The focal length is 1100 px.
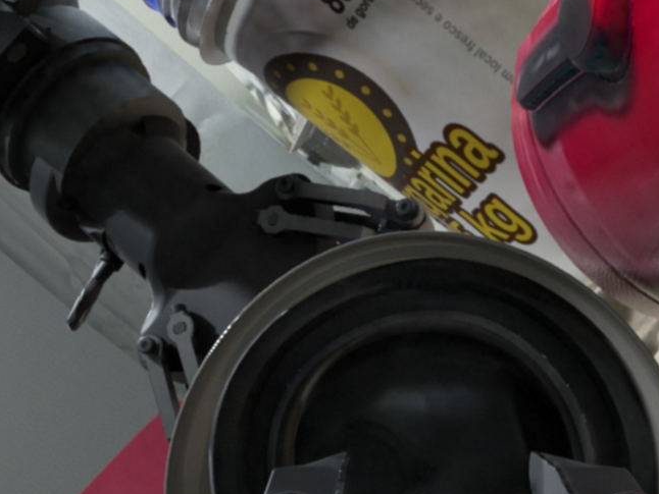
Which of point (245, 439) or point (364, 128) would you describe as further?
point (364, 128)

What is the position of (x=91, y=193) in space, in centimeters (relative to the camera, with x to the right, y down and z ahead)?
(-9.2, -2.1, 43.0)

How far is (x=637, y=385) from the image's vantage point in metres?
0.236

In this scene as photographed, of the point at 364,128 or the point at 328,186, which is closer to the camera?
the point at 328,186

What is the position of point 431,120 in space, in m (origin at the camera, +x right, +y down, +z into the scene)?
(0.049, -0.061, 0.530)

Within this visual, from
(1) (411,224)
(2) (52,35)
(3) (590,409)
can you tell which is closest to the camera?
(3) (590,409)

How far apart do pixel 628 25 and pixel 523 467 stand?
10.4 centimetres

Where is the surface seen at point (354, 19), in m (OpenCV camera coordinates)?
(0.012, -0.107, 0.517)

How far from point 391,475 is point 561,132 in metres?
0.089

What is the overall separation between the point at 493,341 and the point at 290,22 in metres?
0.316

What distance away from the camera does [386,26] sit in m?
0.512

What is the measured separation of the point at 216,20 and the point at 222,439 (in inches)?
14.31

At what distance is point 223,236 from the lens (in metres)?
0.416

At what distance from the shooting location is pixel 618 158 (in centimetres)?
23.1

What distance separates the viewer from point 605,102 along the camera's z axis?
228mm

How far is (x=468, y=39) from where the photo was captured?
19.75 inches

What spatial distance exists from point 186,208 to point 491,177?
7.07 inches

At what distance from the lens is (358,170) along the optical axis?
1620 mm

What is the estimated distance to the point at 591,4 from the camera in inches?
8.44

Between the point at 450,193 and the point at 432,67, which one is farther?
the point at 450,193

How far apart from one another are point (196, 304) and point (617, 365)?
0.208 m

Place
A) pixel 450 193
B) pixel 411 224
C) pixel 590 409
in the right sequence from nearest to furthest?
pixel 590 409
pixel 411 224
pixel 450 193

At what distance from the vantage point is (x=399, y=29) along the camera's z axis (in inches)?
20.09
